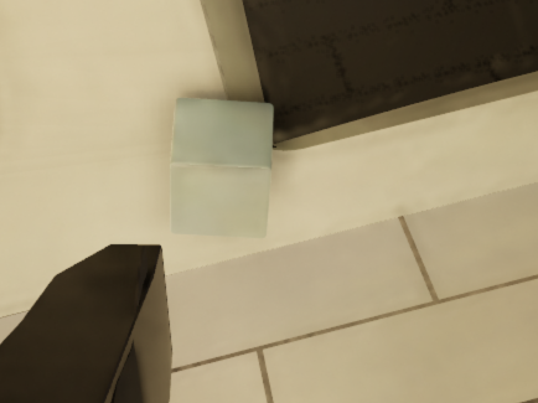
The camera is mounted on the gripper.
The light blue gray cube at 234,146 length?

around 1.3 inches

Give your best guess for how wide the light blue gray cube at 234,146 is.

around 0.9 inches

